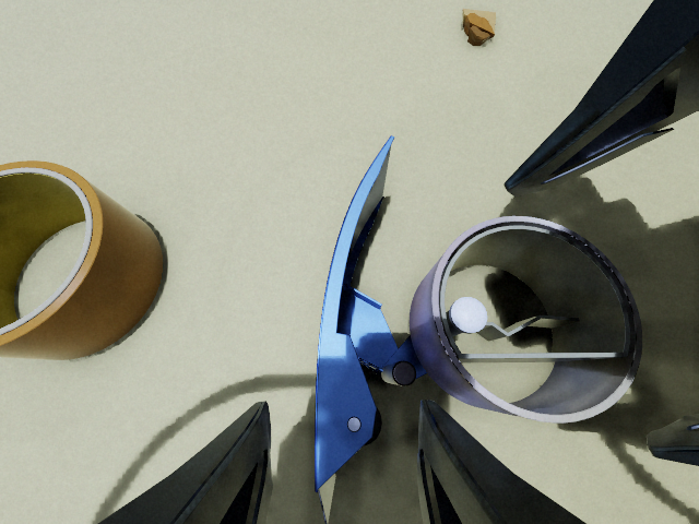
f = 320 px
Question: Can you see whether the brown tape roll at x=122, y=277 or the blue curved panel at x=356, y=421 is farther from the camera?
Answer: brown tape roll

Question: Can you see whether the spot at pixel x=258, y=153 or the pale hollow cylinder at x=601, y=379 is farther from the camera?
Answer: spot at pixel x=258, y=153

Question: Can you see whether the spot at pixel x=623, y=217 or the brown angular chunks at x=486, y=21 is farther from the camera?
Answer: brown angular chunks at x=486, y=21

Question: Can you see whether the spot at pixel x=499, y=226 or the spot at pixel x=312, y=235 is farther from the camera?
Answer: spot at pixel x=312, y=235

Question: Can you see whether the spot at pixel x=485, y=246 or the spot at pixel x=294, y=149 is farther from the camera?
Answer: spot at pixel x=294, y=149

